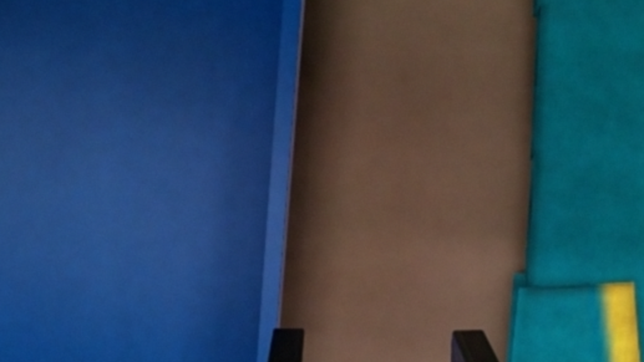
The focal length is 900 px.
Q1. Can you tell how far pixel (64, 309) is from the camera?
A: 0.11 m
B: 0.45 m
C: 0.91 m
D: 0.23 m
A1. B

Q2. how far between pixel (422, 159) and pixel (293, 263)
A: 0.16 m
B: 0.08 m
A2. B

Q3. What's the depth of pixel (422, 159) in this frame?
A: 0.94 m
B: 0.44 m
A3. B

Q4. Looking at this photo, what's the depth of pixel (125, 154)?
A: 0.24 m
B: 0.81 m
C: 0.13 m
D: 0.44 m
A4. D

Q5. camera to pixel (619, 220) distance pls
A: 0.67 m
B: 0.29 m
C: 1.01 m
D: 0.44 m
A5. D

